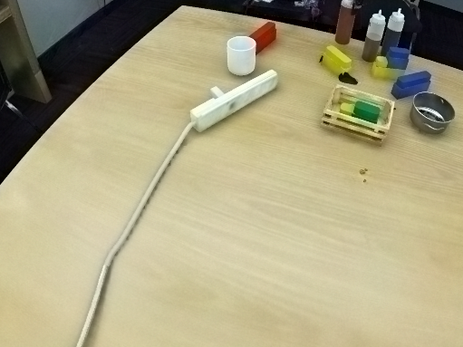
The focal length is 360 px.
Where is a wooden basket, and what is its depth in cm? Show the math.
Position in the image: (332, 104)
Endpoints: (326, 104), (390, 125)
Span in pixels = sqrt((390 - 326)**2 + (125 - 104)**2) = 67 px
Physical span ~ 15.8 cm
Distance = focal length * physical span / span in pixels = 360 * 15.8 / 67 = 84.9 cm
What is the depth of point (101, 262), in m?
0.580
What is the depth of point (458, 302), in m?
0.569
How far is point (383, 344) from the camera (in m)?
0.517
